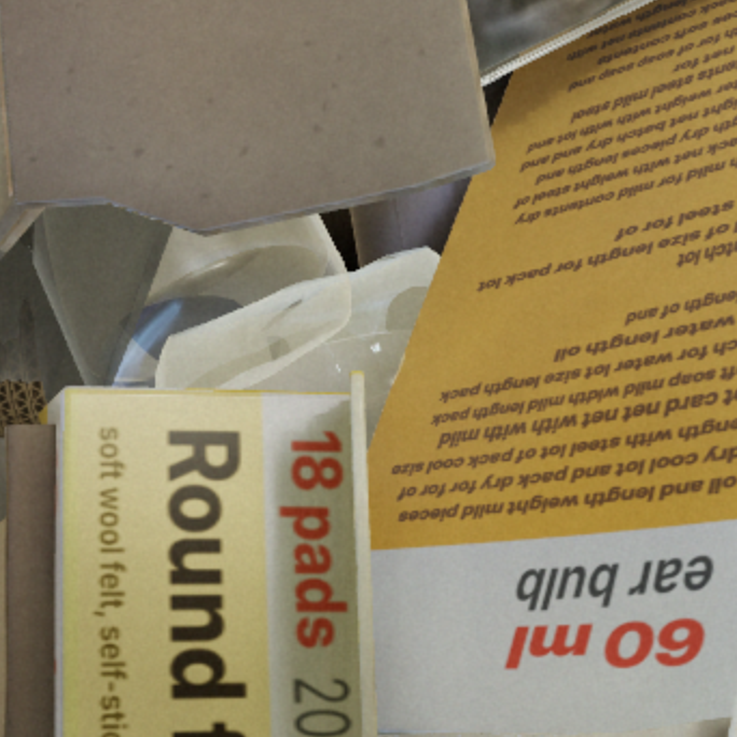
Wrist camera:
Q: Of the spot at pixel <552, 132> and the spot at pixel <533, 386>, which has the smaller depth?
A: spot at pixel <533, 386>
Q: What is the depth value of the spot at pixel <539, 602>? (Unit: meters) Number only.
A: 0.138
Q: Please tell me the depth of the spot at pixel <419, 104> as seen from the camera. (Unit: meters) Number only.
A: 0.107
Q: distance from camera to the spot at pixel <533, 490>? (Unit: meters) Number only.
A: 0.147
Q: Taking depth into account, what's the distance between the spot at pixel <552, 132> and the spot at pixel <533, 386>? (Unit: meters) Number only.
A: 0.040
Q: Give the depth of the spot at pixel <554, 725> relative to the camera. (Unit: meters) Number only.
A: 0.129
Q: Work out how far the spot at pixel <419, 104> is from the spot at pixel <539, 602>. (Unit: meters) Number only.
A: 0.051
